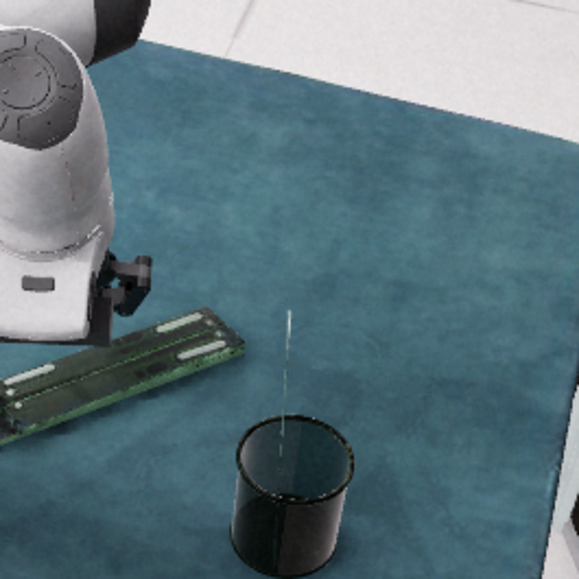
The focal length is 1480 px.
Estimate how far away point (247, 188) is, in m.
1.486
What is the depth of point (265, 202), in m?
1.473
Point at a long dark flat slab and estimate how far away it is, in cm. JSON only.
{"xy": [16, 405], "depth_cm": 123.0}
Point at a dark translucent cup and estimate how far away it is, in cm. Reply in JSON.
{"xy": [313, 486], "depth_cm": 118.5}
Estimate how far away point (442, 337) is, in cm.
135.5
